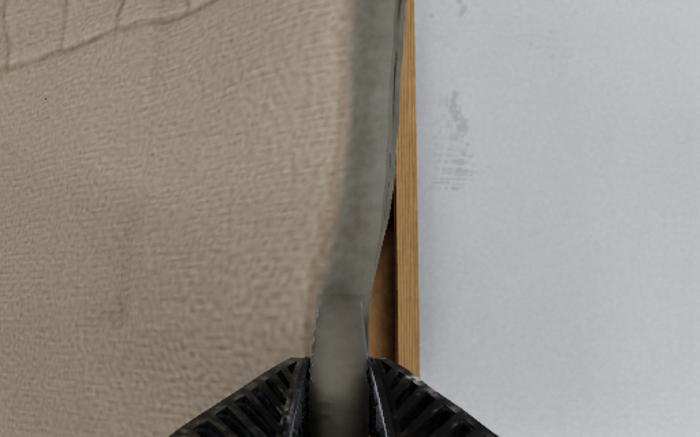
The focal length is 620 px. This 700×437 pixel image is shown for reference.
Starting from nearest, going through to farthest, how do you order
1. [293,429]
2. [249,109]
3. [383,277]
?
[293,429] → [249,109] → [383,277]

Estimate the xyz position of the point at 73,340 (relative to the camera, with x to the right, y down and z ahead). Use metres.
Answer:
(-0.084, 0.037, 0.188)

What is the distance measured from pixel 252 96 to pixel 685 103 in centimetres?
19.7

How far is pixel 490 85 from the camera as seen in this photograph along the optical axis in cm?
26.5

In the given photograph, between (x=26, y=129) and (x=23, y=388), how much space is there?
0.089 m

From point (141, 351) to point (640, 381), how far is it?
0.653ft

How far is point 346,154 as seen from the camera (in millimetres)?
144

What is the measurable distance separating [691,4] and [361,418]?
0.828 ft

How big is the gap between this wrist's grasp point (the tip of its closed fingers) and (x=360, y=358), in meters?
0.011

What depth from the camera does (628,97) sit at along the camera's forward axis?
264mm

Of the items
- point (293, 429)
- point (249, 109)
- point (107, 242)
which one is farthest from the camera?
point (107, 242)

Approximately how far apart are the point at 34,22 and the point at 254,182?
12.6cm

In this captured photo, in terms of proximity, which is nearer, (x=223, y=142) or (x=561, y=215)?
(x=223, y=142)

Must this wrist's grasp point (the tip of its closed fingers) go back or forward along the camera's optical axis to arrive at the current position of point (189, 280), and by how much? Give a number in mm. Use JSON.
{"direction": "forward", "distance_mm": 44}

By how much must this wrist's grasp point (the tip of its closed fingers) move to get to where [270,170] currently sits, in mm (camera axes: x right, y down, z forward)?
(-18, -41, 43)

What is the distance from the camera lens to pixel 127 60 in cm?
19.3

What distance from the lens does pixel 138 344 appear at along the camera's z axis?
0.551 ft

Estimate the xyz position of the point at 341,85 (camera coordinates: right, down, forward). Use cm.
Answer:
(-0.2, -3.2, 14.8)

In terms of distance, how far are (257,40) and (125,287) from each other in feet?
0.260

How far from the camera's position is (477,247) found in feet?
0.852

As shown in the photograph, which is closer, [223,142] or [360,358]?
[360,358]

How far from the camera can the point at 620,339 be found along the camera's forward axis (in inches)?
10.10

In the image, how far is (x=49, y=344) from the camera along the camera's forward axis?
7.69 inches

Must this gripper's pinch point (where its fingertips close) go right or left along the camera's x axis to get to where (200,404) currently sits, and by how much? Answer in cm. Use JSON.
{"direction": "left", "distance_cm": 3.6}

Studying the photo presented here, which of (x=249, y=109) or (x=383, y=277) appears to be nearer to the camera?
(x=249, y=109)

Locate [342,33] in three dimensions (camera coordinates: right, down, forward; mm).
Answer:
(-2, -45, 150)

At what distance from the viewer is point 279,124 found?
15.6cm
